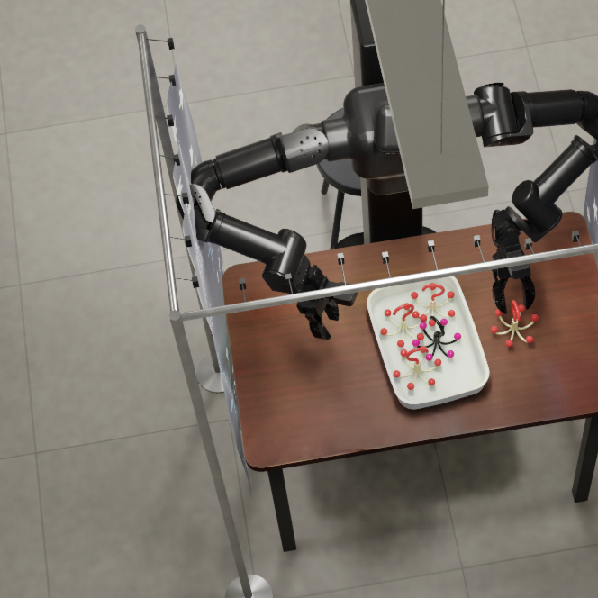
Q1. Now find how far pixel (372,152) is from the black hook at pixel (449,355).
A1. Close to 0.70 m.

Q2. ok so the black hook at pixel (449,355) and pixel (149,165), which one is further away from the camera in this shot
A2. Pixel (149,165), by depth.

Q3. For this image, determine the depth of pixel (576,514).
A3. Depth: 5.09 m.

Q4. Which is nearest the camera out of pixel (372,152) and pixel (305,79)?
A4. pixel (372,152)

Q5. Can you tell me which is farther away, pixel (272,548) or pixel (306,21)?
A5. The farther one is pixel (306,21).

Q6. distance from camera to pixel (232,527)?
A6. Depth: 4.52 m.

